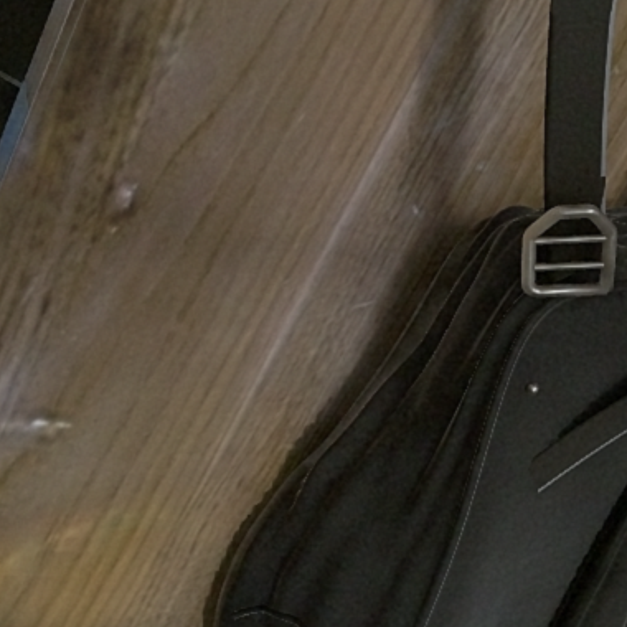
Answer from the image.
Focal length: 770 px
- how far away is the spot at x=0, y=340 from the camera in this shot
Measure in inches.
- 9.3 inches.
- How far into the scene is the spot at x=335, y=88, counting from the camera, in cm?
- 24.3 centimetres.
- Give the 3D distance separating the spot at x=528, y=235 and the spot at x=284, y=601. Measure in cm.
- 16.6 centimetres.
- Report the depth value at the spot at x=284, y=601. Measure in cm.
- 29.3 centimetres.
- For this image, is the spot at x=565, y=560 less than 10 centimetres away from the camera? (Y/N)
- N.
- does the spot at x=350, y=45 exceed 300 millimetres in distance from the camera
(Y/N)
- N.
